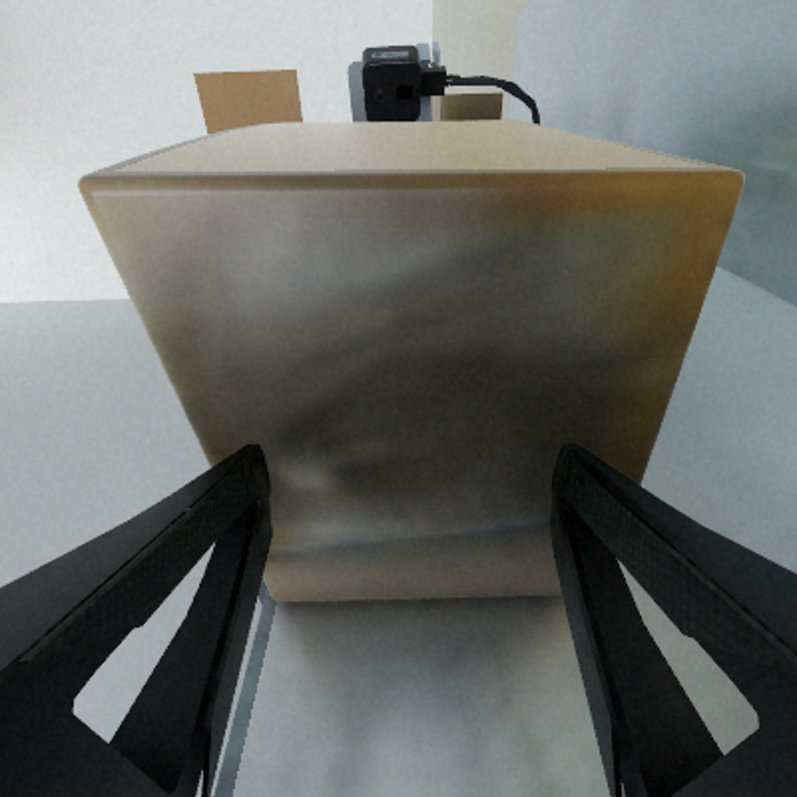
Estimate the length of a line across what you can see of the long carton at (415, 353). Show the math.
True span: about 15.5 cm
Endpoints: (410, 122), (421, 597)
Span in the image = sqrt((421 - 410)^2 + (597 - 122)^2) = 475 px
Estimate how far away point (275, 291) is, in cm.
8.7
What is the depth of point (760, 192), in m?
0.398
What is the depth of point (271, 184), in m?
0.076
